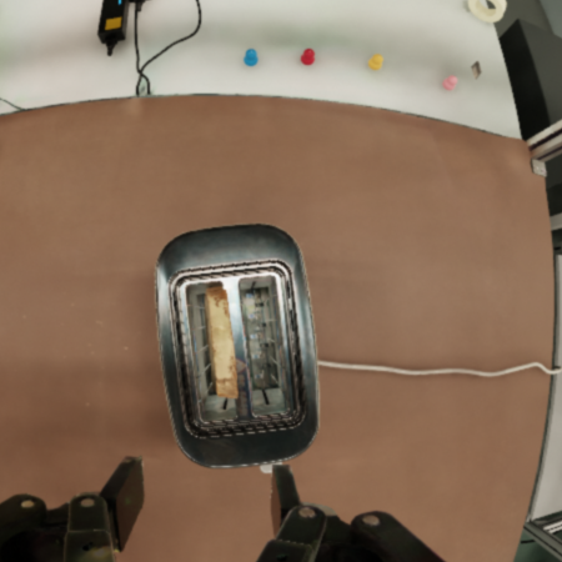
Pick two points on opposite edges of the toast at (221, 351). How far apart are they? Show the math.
Actual span ≈ 10.8 cm
Endpoints: (213, 287), (227, 396)
Span in the image = √((227 - 213)² + (396 - 287)²) = 110 px
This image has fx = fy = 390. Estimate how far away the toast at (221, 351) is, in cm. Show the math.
Distance from the camera = focal length · actual span / span in the image = 390 · 10.8 / 110 = 38.3 cm
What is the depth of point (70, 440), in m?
0.562
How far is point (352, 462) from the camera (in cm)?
57.5
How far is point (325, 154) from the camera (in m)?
0.568
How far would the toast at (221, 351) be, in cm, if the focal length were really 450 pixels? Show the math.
Distance from the camera = focal length · actual span / span in the image = 450 · 10.8 / 110 = 44.2 cm
